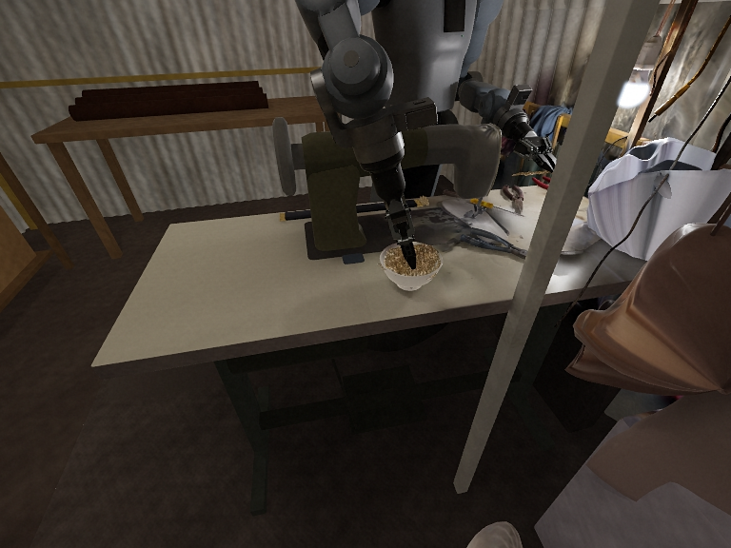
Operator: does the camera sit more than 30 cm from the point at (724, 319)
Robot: yes
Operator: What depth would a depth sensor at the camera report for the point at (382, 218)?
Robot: roughly 87.6 cm
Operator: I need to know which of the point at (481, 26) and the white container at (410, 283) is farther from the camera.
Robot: the point at (481, 26)
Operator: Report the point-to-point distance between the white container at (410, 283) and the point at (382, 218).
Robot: roughly 32.5 cm
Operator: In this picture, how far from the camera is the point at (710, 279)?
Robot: roughly 40.1 cm
